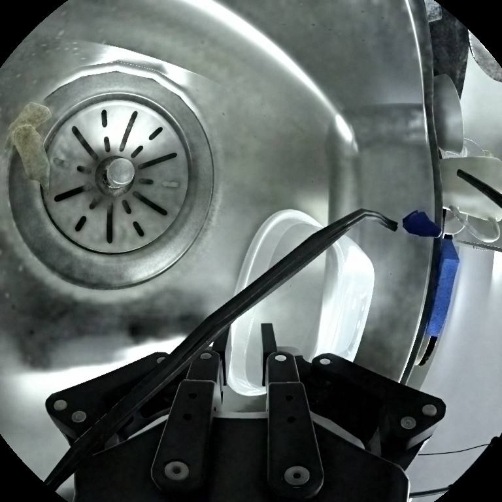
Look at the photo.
The blue sponge at pixel (436,323) closer than 43 cm to the fingertips?
=> Yes.
Please give the three-axis offset from the jaws to the point at (397,174).
=> Right by 18.8 cm, up by 14.3 cm and forward by 9.8 cm.
Report the point at (232,411)'s offset above or below the gripper's aim line in the tool frame.
=> Down by 9.1 cm.
how far till the fingertips are even with the point at (232,411)
=> 1.8 cm.
in the cam frame, jaws up or down toward the point at (301,203)
=> Up.
